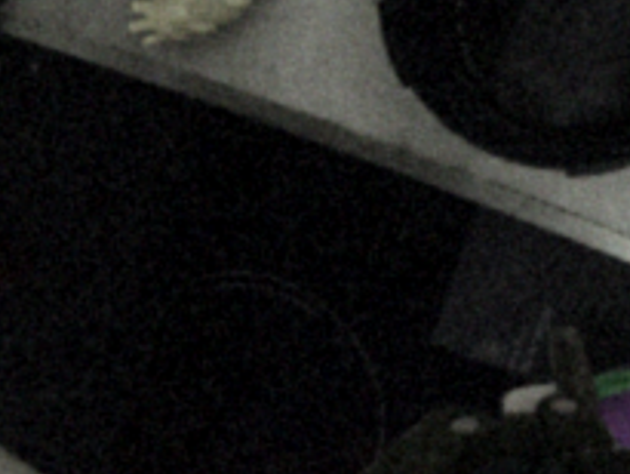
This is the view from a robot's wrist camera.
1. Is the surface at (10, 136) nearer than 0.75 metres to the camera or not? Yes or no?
Yes.
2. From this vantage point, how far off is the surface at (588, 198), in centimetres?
Approx. 27.8 centimetres.
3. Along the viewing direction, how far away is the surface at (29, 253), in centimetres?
Approx. 40.6 centimetres.
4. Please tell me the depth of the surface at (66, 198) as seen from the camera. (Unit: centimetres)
Approx. 38.3 centimetres.
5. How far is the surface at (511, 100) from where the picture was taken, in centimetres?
Approx. 28.1 centimetres.
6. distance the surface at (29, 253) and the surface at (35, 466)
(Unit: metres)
Approx. 0.157 metres.
